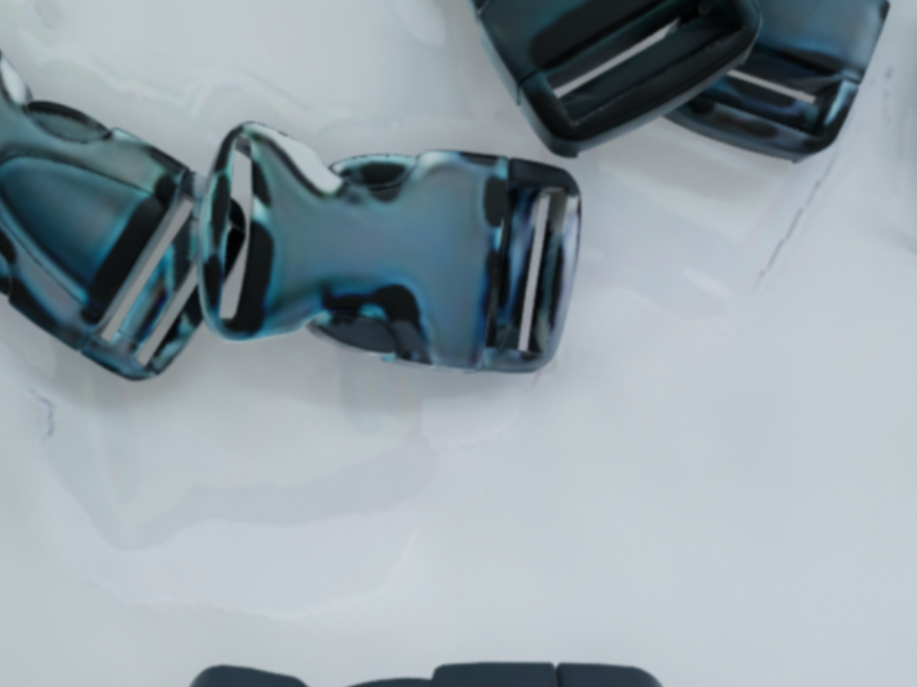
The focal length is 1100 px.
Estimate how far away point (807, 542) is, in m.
0.151
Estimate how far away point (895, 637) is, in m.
0.152
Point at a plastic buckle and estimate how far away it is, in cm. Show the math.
Location: (432, 276)
Edges: (198, 226), (575, 278)
Size in the image = sqrt((575 - 198)^2 + (278 - 226)^2) = 381 px
Actual size ≈ 4.8 cm
Depth = focal length * actual size / size in the image = 1100 * 4.8 / 381 = 13.9 cm
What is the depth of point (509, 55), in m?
0.132
